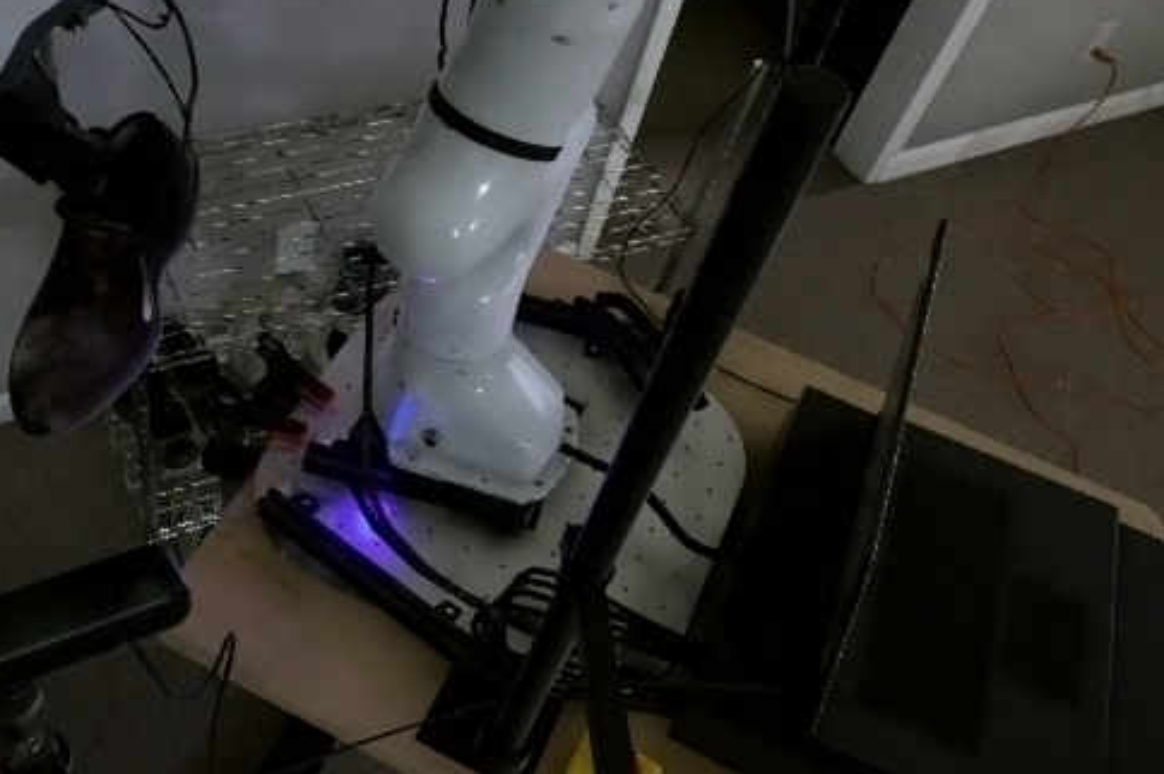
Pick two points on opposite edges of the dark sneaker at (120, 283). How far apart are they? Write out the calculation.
Actual size: about 29.1 cm
Edge pixels: (79, 427), (167, 120)
Size in the image = sqrt((167 - 79)^2 + (427 - 120)^2) = 319 px
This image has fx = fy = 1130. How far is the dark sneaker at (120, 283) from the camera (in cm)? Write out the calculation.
Depth = focal length * actual size / size in the image = 1130 * 29.1 / 319 = 103.1 cm
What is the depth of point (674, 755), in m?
1.048
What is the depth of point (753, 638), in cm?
104.3
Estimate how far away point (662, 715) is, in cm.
103.1
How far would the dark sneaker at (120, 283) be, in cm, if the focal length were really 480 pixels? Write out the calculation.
Depth = focal length * actual size / size in the image = 480 * 29.1 / 319 = 43.8 cm
